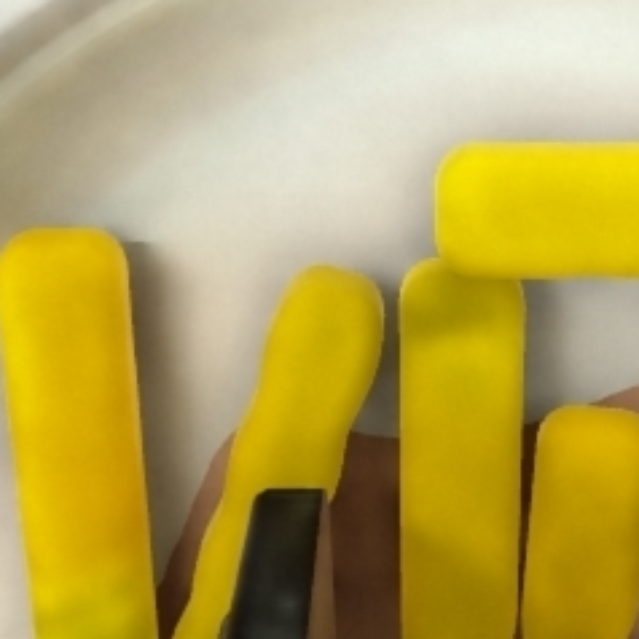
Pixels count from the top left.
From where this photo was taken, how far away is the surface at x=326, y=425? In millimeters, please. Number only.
146

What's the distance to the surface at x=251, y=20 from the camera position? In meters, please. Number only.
0.14

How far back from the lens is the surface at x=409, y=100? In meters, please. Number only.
0.15

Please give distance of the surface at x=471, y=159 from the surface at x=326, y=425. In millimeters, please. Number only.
27

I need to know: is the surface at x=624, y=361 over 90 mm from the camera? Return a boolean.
true

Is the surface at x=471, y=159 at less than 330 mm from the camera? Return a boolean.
true

